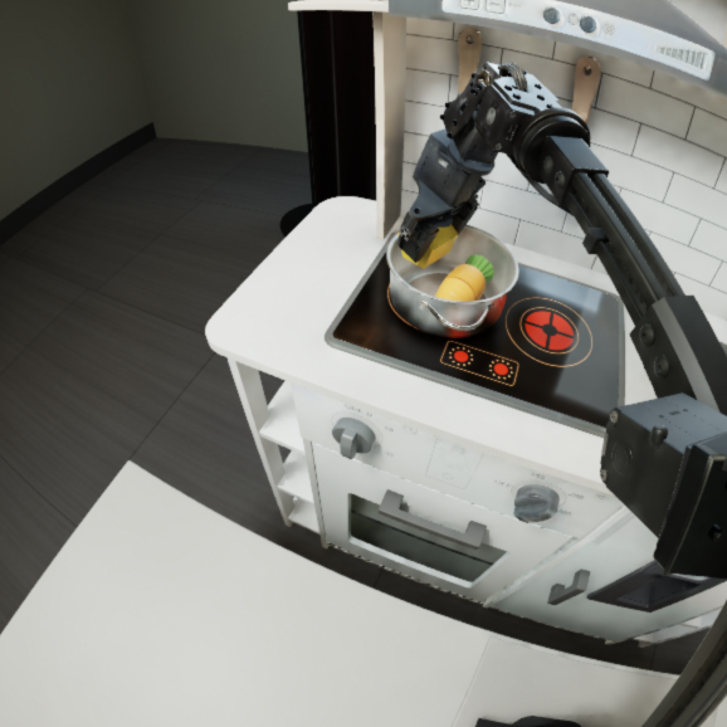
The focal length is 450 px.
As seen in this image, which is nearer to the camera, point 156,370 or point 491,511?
point 491,511

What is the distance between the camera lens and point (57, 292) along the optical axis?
1275 mm

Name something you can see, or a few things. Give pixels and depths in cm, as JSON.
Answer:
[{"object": "oven knob", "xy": [537, 510], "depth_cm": 35.6}, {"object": "oven door", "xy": [455, 532], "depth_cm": 45.5}]

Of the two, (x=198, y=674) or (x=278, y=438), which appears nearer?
(x=198, y=674)

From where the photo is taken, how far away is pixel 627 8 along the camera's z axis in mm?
205

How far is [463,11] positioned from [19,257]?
190.2cm

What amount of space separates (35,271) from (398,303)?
1.616 metres

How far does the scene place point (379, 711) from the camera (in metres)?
0.299

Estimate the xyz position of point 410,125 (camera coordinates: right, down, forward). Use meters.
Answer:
(0.056, -0.258, 0.441)

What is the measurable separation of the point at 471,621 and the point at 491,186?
717mm

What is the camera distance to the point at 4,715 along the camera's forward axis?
0.781 feet

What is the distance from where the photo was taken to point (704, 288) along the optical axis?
1.374 ft

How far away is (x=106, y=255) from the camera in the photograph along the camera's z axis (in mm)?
1401

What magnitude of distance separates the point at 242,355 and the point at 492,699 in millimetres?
378

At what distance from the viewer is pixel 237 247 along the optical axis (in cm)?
141.6

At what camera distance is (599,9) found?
211 millimetres

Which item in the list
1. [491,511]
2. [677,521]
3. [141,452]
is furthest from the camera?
[141,452]

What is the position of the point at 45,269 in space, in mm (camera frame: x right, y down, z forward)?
(-1187, -340, 1360)
